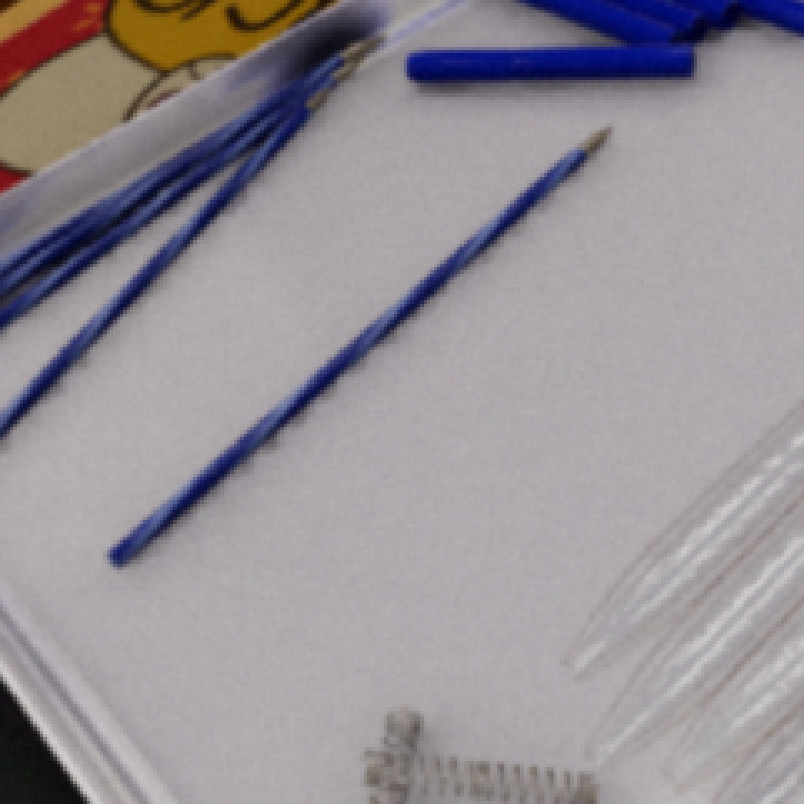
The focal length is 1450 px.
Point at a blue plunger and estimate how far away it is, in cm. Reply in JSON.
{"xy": [455, 65], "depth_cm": 27.6}
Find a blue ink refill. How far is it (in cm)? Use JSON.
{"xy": [285, 95], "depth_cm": 28.2}
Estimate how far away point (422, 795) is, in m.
0.173
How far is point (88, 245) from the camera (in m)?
0.265
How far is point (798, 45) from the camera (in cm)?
27.1
